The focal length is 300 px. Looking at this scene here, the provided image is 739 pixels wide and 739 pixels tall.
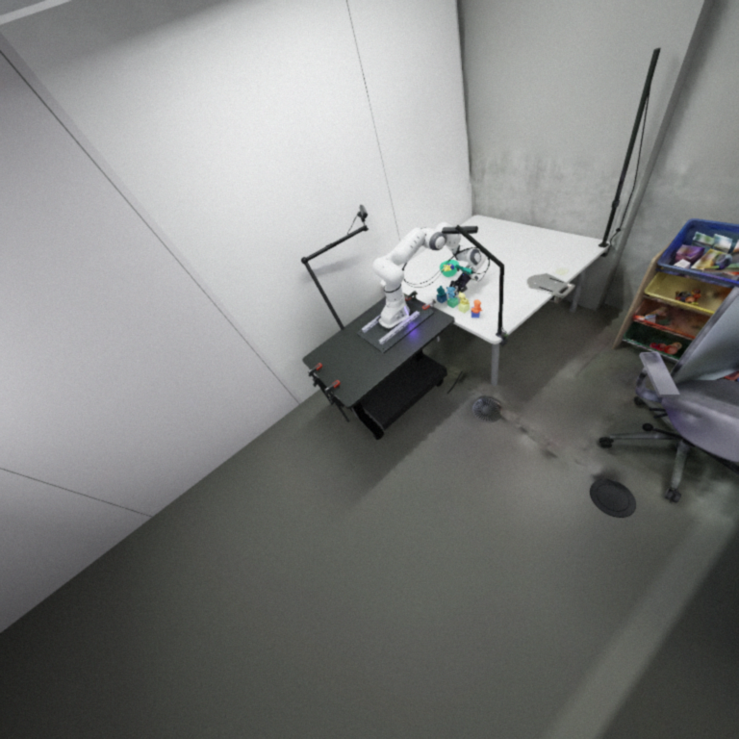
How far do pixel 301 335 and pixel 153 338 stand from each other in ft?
3.230

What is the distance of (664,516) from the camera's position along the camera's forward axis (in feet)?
5.143

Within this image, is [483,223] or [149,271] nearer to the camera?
[149,271]

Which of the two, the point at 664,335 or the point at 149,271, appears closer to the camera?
the point at 149,271

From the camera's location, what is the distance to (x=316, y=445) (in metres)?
2.473

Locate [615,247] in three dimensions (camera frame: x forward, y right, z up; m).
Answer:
(2.108, 1.738, 0.860)

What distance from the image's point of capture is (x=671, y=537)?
4.952 ft

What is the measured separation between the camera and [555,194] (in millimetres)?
2203

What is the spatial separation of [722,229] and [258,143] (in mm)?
2561

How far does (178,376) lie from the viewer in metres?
2.029

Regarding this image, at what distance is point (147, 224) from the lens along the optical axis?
154.5 centimetres

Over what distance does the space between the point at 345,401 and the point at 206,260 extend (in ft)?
3.885

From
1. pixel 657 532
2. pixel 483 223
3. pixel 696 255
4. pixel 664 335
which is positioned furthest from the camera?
pixel 483 223

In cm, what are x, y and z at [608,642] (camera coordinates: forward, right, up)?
(135.1, 108.3, -123.6)

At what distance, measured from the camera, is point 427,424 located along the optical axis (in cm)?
229.6

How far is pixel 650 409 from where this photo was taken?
161.9 cm

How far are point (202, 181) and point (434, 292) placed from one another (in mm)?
1621
